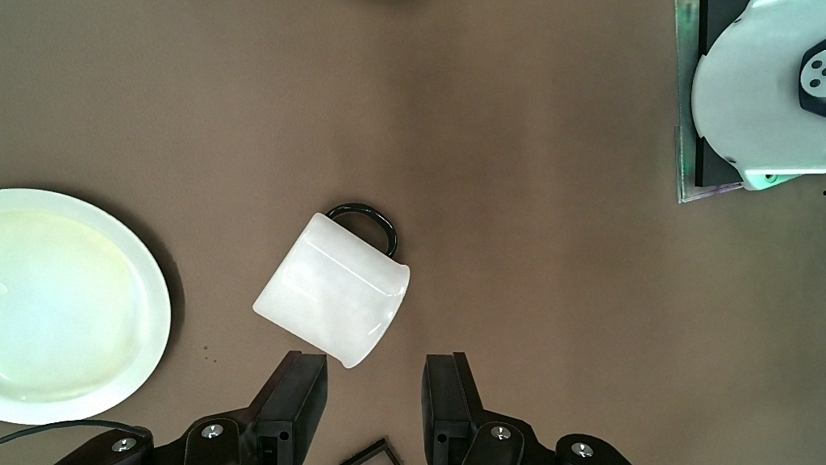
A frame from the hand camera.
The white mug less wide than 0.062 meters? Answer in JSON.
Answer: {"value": false}
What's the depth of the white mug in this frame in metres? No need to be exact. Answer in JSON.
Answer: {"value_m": 0.29}
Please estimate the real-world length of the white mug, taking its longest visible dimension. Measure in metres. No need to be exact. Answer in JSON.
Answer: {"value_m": 0.12}
